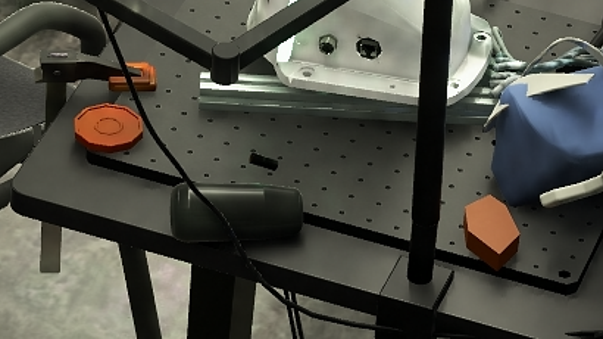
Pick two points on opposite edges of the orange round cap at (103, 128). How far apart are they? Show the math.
True span ≈ 6.2 cm
Edges: (73, 128), (142, 128)
Span in the image = 142 - 73 = 69 px
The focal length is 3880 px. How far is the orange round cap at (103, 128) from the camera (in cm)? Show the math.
Distance = focal length · true span / span in the image = 3880 · 6.2 / 69 = 348.6 cm
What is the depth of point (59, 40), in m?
4.88
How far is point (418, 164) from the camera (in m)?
3.25
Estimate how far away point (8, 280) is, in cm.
448.9
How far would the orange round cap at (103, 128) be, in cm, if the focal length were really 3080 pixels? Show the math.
Distance = focal length · true span / span in the image = 3080 · 6.2 / 69 = 276.8 cm
